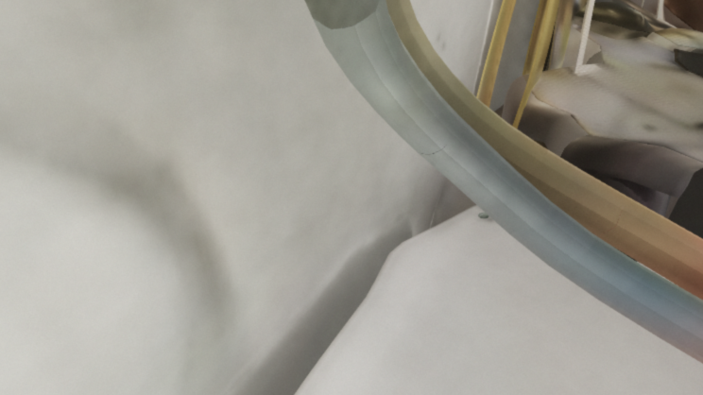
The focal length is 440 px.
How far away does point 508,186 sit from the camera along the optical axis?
87 millimetres

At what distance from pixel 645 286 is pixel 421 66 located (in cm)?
5.9

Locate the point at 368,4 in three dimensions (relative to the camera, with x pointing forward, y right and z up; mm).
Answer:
(57, 2, 25)

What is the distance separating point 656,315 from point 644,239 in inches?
0.66

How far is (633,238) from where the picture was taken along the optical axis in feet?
0.298

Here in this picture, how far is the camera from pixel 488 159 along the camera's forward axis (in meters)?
0.086

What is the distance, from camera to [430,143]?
0.083 m

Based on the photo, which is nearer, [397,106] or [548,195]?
[397,106]

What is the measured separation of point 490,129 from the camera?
94 mm

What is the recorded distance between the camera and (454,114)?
0.275 feet

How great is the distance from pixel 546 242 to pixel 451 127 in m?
0.030

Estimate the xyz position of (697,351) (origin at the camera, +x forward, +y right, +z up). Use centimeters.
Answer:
(7.7, 6.1, -2.7)

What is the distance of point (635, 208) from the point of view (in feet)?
0.301

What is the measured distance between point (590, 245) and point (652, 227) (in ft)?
0.052

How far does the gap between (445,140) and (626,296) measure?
1.76 inches

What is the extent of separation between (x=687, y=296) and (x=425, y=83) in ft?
0.202

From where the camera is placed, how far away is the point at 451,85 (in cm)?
9.0

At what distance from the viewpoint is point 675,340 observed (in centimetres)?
7.9

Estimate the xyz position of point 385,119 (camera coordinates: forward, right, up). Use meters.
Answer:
(0.081, 0.007, 0.015)
